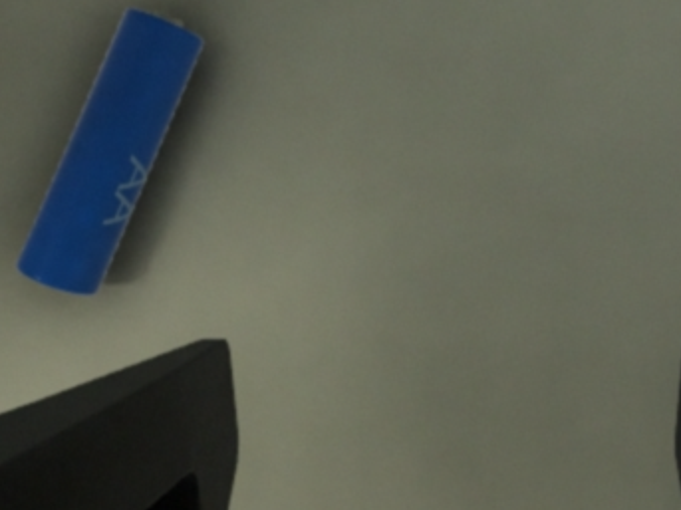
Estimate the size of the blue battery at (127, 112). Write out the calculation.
Actual span ≈ 4.9 cm
Opposite edges: (53, 287), (169, 16)
Span in the image = sqrt((169 - 53)^2 + (287 - 16)^2) = 295 px
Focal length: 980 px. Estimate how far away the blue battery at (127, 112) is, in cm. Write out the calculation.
Depth = focal length * actual span / span in the image = 980 * 4.9 / 295 = 16.3 cm
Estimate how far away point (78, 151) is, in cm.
16.4
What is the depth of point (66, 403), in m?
0.070
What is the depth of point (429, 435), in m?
0.171
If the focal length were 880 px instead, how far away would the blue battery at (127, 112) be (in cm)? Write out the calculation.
Depth = focal length * actual span / span in the image = 880 * 4.9 / 295 = 14.6 cm
